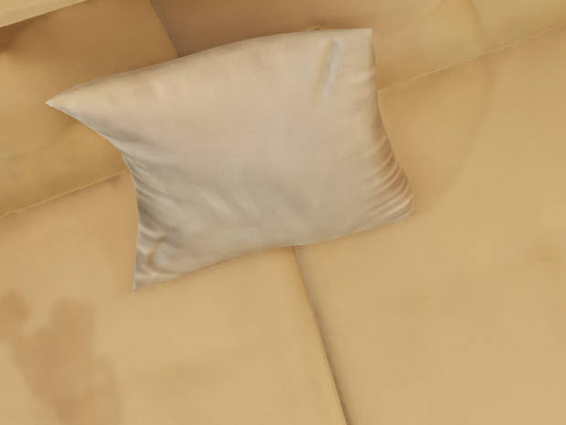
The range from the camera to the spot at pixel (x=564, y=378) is two hundred thirty-nine centimetres.
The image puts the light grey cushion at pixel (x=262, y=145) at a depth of two hundred twenty centimetres.
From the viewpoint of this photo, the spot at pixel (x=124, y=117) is two hundred fifteen centimetres away.
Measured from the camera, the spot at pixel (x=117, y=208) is two hundred forty-nine centimetres away.
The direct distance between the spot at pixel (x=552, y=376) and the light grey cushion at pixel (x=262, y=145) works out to fifty-five centimetres.
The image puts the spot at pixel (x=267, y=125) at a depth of two hundred seventeen centimetres.
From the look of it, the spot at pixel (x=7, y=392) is two hundred forty-nine centimetres from the camera.
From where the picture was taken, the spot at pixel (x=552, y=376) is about two hundred thirty-nine centimetres away.
